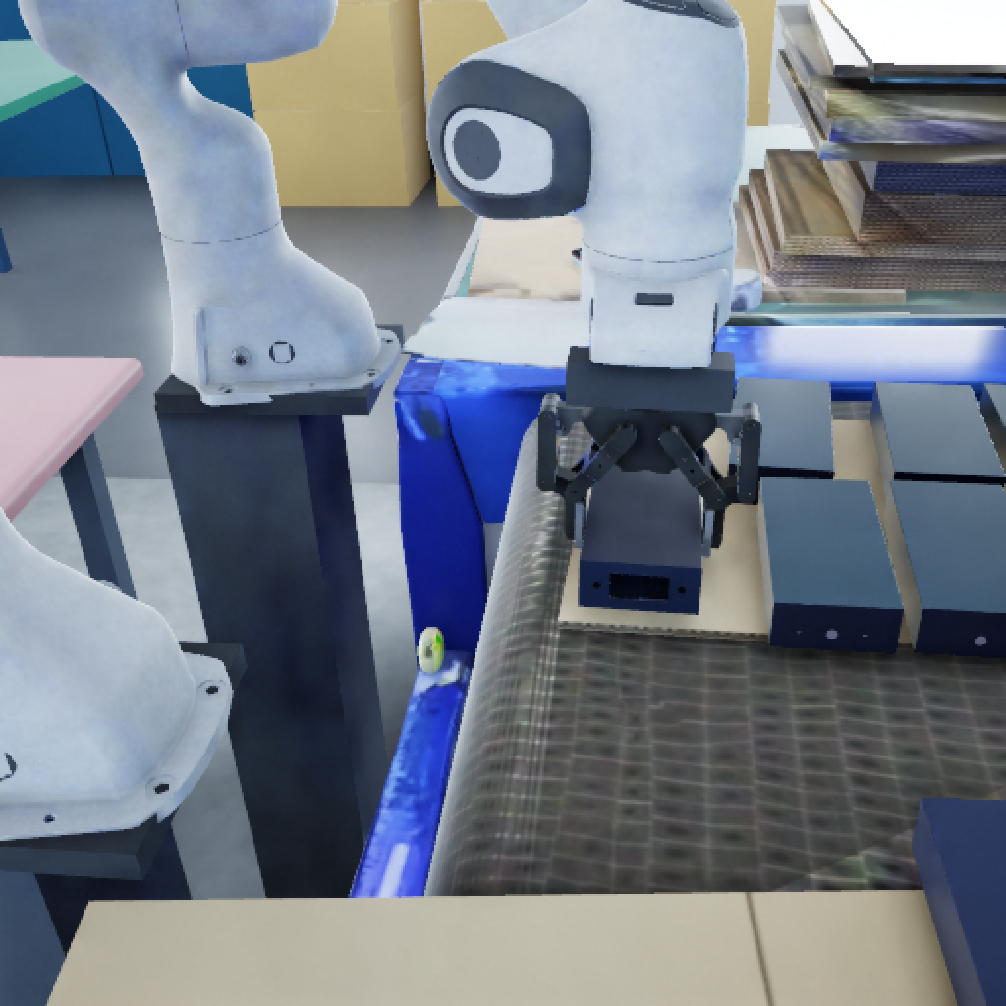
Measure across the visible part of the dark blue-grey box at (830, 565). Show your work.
True size: about 8.0 cm
Opposite edges: (762, 565), (891, 565)
Size in pixels = 891 - 762 = 129 px
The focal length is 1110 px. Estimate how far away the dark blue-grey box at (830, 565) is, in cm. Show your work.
Depth = focal length * true size / size in pixels = 1110 * 8.0 / 129 = 68.8 cm
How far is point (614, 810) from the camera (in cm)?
59.2
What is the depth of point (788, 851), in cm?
56.3
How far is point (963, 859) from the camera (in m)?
0.50
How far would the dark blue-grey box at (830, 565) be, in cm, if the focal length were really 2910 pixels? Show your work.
Depth = focal length * true size / size in pixels = 2910 * 8.0 / 129 = 180.5 cm
